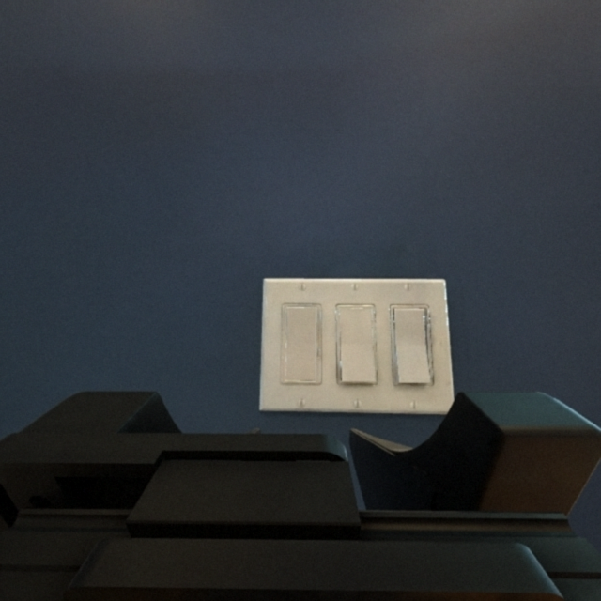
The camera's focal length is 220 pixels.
To line the hand up with the wall light switch @ (409, 292), how far left or right, and how far up or down? (Unit: millimetres)
=> right by 91, up by 75
my fingertips and the switch paddle @ (300, 349): how far apart? (Unit: millimetres) Number only.
=> 62
For alignment with the spot at pixel (319, 320), what lateral step should the arm take? (Unit: millimetres)
=> right by 13
In which lateral direction, left or right, does the spot at pixel (387, 335) sit relative to the gripper?
=> right
